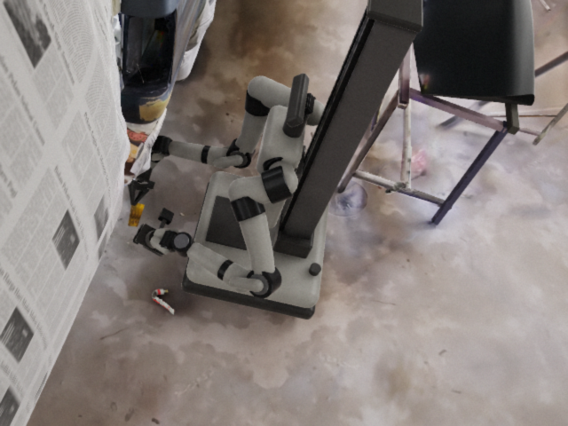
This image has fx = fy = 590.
Operator: depth of the thin rectangular panel at (134, 212)
[A] 1.45 meters
[B] 2.12 meters
Robot: B
Operator: depth of point (500, 194)
[A] 1.50 meters
[B] 2.79 meters
[C] 0.81 meters
Robot: B
Operator: depth of point (277, 331)
[A] 4.44 meters
[B] 9.19 meters
[C] 2.15 meters
[D] 1.04 meters
Robot: C
Operator: depth of point (254, 259)
[A] 2.77 meters
[B] 1.66 meters
Robot: B
